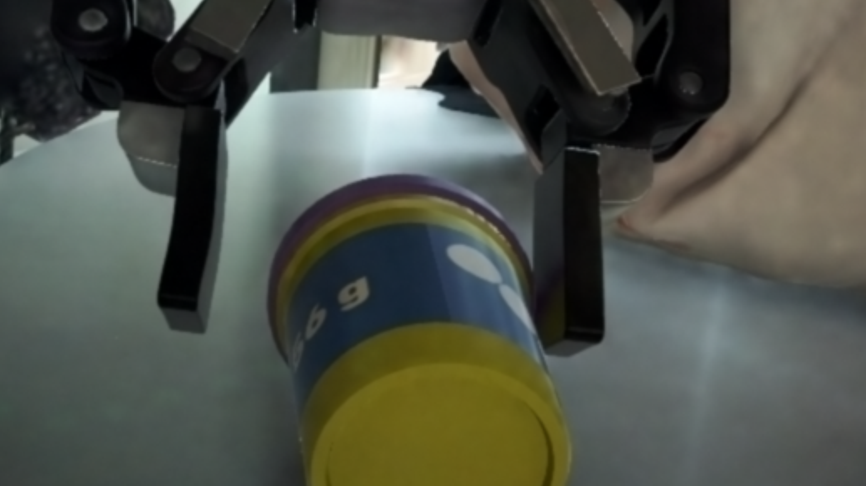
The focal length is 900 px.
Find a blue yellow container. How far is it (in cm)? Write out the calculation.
Position in the image: (389, 414)
Opposite edges: (295, 404), (545, 357)
Size in the image = sqrt((545 - 295)^2 + (404 - 357)^2) = 254 px
Real size ≈ 3.7 cm
Distance from the camera = focal length * real size / size in the image = 900 * 3.7 / 254 = 13.1 cm
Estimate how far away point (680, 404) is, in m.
0.200
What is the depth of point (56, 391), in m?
0.179
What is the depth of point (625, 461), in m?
0.172
